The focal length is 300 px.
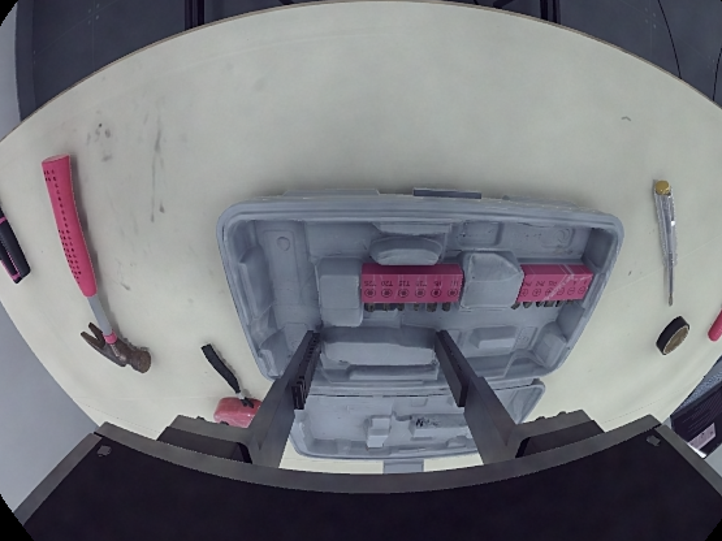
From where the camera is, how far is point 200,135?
11.7 cm

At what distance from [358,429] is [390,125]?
240 mm

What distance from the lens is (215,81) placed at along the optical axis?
0.338 ft

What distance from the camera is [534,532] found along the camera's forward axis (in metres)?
0.033

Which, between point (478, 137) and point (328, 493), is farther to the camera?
point (478, 137)

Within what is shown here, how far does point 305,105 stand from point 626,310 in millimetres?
258

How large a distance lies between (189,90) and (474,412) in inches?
7.15

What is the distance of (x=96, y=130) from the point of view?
0.361 feet

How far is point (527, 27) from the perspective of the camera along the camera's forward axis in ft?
0.277

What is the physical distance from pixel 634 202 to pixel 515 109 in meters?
0.101

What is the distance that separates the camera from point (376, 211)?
111mm

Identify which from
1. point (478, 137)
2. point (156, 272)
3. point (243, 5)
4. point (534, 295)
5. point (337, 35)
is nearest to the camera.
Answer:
point (337, 35)

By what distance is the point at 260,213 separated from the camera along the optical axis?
0.112 metres

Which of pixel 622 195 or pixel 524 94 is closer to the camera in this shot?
pixel 524 94

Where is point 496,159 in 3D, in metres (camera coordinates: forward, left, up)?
(0.120, -0.061, 0.050)

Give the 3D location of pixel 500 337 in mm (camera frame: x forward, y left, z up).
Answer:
(164, -83, -41)

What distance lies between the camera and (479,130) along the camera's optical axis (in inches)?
4.46
